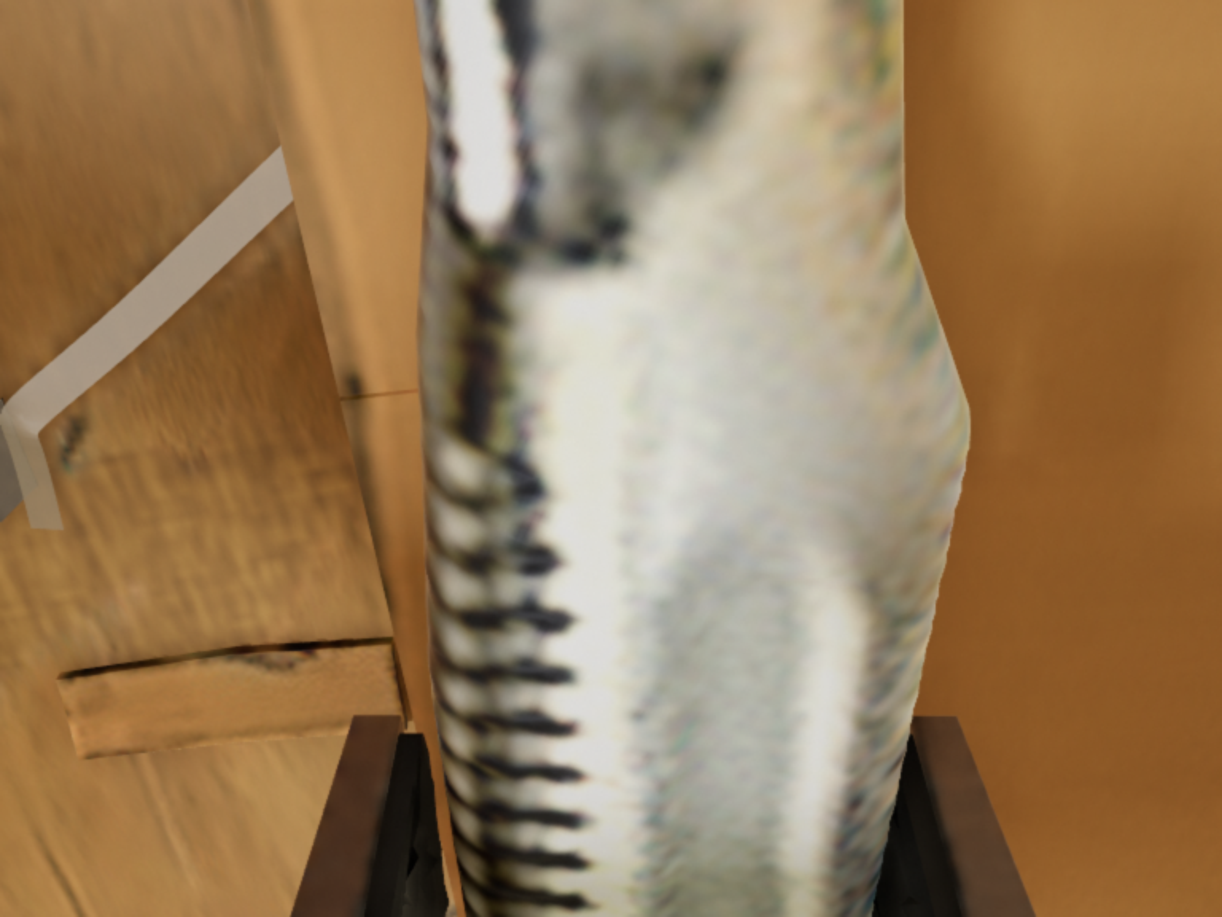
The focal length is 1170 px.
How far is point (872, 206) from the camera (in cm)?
6.3
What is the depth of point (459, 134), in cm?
6.1
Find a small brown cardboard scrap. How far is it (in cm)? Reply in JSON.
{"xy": [163, 686], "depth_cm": 25.8}
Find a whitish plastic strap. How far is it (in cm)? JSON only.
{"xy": [172, 290], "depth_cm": 21.7}
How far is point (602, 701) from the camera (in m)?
0.081
